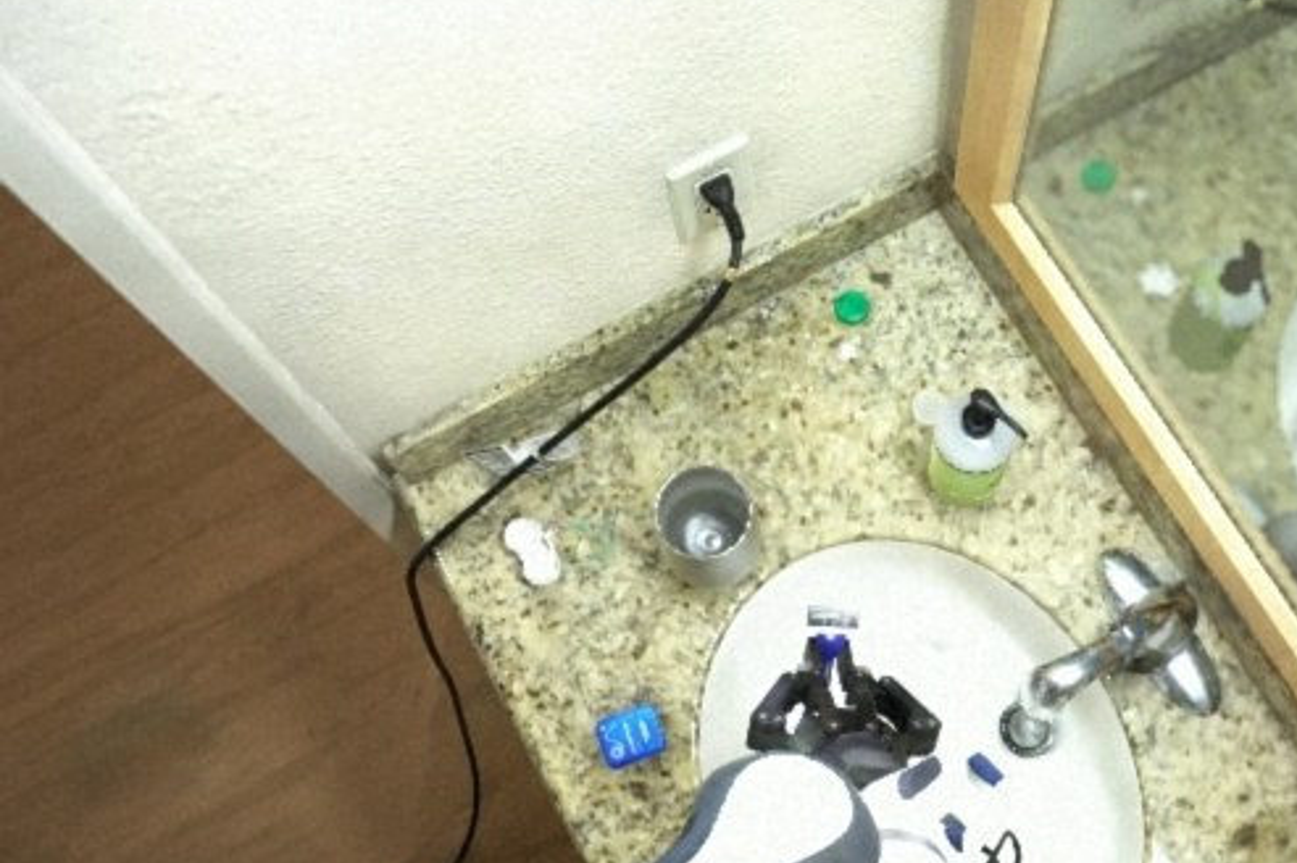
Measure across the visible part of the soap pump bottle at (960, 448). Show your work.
Real span ≈ 6.4 cm
Endpoints: (934, 441), (1009, 462)
Span in the image = √((1009 - 934)² + (462 - 441)²) = 78 px
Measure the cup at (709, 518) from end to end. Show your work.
Real span ≈ 10.2 cm
Endpoints: (709, 466), (709, 588)
Span in the image = 588 - 466 = 122 px
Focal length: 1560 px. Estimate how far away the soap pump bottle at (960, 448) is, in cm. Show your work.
Depth = focal length · real span / span in the image = 1560 · 6.4 / 78 = 128.0 cm
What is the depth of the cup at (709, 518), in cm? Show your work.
Depth = focal length · real span / span in the image = 1560 · 10.2 / 122 = 130.4 cm
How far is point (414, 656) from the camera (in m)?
2.16
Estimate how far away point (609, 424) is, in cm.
138.7
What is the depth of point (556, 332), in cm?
130.5
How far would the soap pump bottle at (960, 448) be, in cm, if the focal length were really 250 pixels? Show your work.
Depth = focal length · real span / span in the image = 250 · 6.4 / 78 = 20.5 cm
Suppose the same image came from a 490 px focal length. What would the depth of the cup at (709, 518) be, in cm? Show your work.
Depth = focal length · real span / span in the image = 490 · 10.2 / 122 = 41.0 cm
